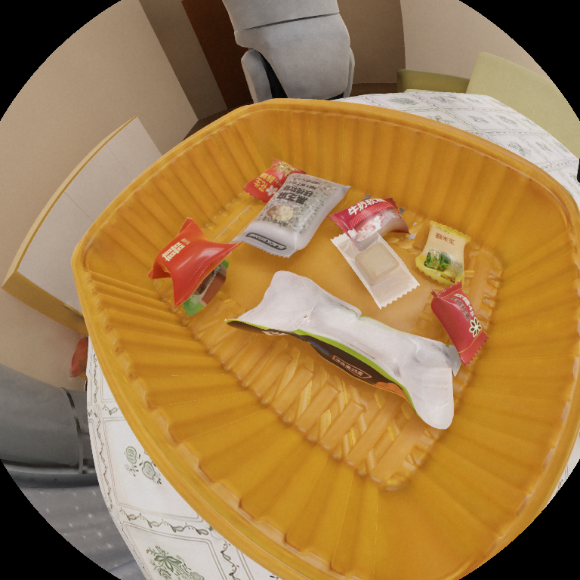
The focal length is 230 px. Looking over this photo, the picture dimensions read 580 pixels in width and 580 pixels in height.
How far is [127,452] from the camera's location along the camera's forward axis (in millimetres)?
107

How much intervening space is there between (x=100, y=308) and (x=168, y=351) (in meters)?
0.04

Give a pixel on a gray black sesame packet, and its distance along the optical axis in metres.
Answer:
(300,212), 0.137 metres

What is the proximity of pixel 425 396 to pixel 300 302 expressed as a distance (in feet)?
0.24

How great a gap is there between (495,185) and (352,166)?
0.10 metres

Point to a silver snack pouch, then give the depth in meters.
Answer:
(349,350), 0.087 meters

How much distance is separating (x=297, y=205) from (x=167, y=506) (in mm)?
214

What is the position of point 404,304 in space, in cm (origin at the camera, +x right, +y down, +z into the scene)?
(6.3, 0.8, 11.7)

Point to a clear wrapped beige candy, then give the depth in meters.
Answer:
(373, 263), 0.115 meters

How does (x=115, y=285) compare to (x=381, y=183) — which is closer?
(x=115, y=285)

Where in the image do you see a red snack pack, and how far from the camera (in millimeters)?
(188, 245), 112 millimeters

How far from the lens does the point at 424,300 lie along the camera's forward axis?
11.5 cm

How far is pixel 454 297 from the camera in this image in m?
0.09

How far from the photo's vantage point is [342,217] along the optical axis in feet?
0.46

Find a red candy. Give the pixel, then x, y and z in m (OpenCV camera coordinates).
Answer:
(461, 321), at (0.079, 0.014, 0.085)

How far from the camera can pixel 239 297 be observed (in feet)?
0.46

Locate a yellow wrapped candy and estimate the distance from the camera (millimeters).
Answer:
(440,257), 113 millimeters

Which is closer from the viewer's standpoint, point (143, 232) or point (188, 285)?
point (188, 285)

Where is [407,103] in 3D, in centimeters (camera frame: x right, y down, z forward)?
(18.7, -29.7, 24.9)

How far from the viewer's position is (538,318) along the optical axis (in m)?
0.06

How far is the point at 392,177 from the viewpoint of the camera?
0.460 ft

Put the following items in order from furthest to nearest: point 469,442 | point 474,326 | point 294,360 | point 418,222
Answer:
point 418,222
point 294,360
point 474,326
point 469,442

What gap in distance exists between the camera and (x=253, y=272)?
148mm
